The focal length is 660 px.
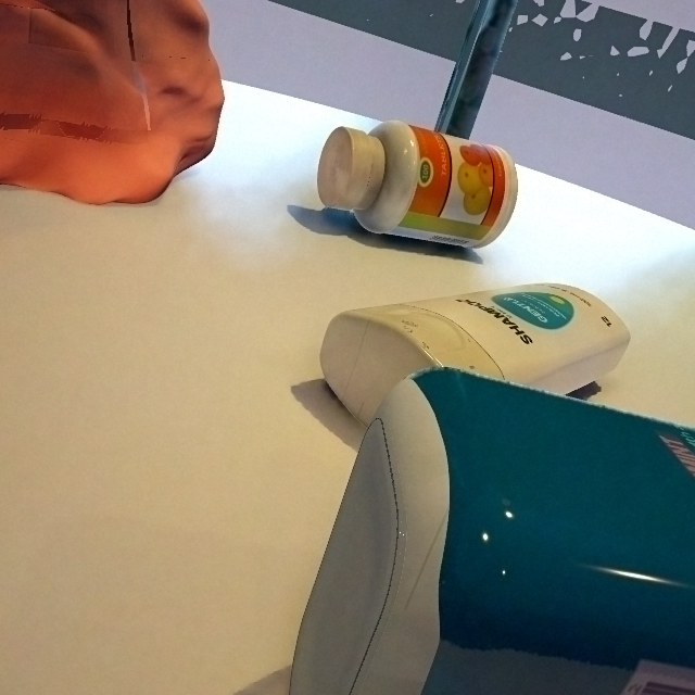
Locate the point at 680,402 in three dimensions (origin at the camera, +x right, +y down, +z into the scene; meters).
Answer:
(0.131, 0.022, 0.258)

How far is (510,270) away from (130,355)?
24.1cm

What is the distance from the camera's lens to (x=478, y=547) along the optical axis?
0.054 meters

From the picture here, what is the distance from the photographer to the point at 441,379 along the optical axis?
0.074 metres

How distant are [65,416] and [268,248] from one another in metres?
0.149

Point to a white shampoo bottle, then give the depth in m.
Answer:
(554, 351), 0.194 m

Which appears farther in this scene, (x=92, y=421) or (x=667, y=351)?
(x=667, y=351)

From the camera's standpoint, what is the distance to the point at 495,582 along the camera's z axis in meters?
0.053

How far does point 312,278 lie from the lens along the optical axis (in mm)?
261

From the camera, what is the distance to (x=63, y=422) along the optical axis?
141 mm

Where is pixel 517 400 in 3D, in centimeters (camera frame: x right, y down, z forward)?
(1.9, 0.6, 7.4)

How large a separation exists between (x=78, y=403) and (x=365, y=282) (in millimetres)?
149

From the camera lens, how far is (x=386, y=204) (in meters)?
0.320

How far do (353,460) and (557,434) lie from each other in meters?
0.094

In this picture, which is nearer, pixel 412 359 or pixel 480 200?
pixel 412 359

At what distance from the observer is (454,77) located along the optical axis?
178.9cm

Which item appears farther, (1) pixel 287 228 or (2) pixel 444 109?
(2) pixel 444 109

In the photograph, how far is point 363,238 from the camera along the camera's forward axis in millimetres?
332
